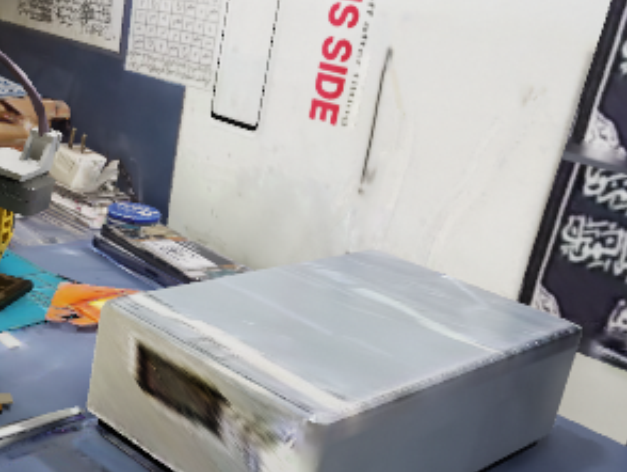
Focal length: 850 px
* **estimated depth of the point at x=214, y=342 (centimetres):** 45.8
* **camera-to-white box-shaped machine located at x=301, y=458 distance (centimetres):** 40.1
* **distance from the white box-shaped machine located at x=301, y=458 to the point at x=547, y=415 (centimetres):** 25.6
